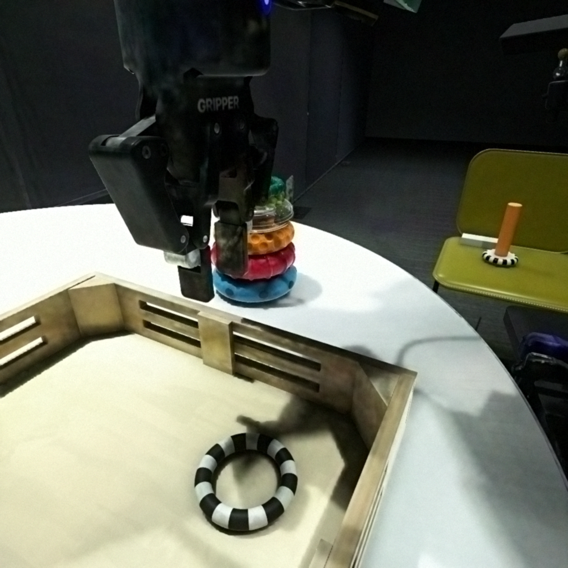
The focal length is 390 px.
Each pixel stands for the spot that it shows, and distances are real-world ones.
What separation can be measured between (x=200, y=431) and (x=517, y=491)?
0.202 meters

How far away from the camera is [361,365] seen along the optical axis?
253mm

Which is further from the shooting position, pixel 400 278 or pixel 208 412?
pixel 400 278

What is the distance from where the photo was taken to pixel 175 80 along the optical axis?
177 millimetres

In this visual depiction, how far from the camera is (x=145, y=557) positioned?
19.9 cm

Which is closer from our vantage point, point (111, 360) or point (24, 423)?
point (24, 423)

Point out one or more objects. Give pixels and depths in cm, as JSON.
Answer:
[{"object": "white block", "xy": [479, 243], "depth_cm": 139.6}]

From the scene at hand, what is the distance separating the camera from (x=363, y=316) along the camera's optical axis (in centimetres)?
40.1

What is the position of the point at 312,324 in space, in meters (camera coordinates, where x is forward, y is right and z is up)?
(0.387, 0.028, -0.040)

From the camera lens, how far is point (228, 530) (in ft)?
0.692

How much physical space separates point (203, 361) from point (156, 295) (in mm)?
69

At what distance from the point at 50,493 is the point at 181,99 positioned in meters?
0.232

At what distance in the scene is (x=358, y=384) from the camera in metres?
0.259

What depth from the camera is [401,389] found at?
0.765ft

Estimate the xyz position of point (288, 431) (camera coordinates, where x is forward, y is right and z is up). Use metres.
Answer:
(0.269, 0.003, -0.102)

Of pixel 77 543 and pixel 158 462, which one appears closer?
pixel 77 543

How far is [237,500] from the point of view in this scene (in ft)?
0.741

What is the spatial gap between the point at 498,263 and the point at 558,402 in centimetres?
91.8
